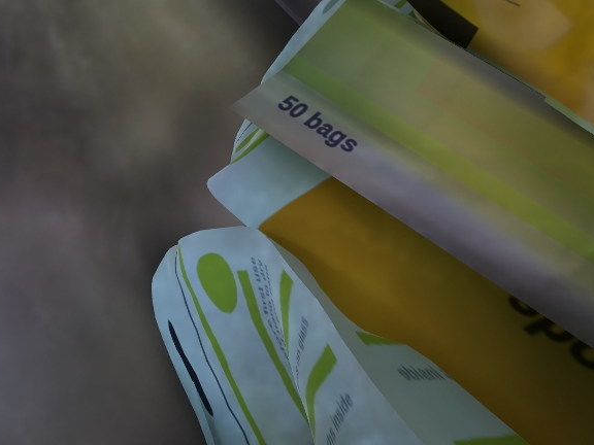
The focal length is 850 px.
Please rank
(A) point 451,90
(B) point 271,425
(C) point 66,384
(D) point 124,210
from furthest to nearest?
1. (D) point 124,210
2. (C) point 66,384
3. (B) point 271,425
4. (A) point 451,90

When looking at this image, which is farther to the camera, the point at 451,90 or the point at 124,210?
the point at 124,210

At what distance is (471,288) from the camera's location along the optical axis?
29.5 centimetres

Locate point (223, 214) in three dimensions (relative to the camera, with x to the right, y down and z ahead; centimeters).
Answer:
(-3.9, -0.4, 45.9)

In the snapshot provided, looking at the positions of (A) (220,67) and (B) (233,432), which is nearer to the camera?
(B) (233,432)

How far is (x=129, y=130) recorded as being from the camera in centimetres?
48.4

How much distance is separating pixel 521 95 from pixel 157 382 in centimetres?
25.7

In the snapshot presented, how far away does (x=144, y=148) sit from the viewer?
47.8cm

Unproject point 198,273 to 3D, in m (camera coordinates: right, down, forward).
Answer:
(-0.042, 0.022, 0.368)

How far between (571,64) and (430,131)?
0.175 ft

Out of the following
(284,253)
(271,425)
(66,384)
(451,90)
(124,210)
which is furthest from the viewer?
(124,210)

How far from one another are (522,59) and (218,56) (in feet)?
0.894

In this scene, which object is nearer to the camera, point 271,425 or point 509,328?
point 509,328

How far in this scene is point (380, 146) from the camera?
28.8 centimetres

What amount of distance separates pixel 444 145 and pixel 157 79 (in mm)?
263

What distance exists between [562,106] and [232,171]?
0.146 metres

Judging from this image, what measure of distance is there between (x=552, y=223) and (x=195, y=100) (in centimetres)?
28.0

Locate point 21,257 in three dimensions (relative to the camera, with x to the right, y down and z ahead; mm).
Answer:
(-148, 19, 465)

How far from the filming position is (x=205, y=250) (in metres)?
0.359

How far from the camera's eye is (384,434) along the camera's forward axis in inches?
9.65

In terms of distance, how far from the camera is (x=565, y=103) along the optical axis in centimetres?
23.5

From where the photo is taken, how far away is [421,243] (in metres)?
0.305

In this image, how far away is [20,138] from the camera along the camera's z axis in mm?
490
